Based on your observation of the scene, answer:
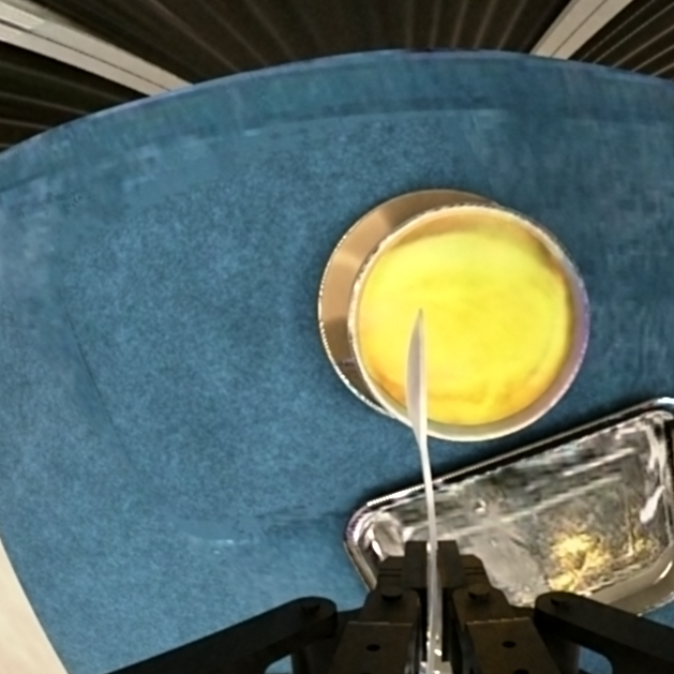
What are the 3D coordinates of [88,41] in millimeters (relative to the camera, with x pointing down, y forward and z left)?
(-297, 414, 250)

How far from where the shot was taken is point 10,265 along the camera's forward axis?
0.336 metres

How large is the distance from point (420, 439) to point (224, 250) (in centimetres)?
20.8

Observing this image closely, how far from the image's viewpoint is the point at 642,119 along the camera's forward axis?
0.861 feet

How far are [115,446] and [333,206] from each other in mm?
234

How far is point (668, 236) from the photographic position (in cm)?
27.6

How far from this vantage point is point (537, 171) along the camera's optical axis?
28.1cm

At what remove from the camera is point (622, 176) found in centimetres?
27.3

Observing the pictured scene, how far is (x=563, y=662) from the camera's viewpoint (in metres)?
0.085

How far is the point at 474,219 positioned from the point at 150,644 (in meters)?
0.457

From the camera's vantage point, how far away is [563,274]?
0.794 feet

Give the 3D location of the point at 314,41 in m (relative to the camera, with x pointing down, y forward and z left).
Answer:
(-0.405, 0.626, 0.042)

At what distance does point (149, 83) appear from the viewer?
59.2 cm

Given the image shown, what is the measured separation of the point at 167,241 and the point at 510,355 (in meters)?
0.221

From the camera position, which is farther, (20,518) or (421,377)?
(20,518)

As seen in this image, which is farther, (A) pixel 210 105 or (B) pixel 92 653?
(B) pixel 92 653

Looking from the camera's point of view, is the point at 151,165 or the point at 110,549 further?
the point at 110,549
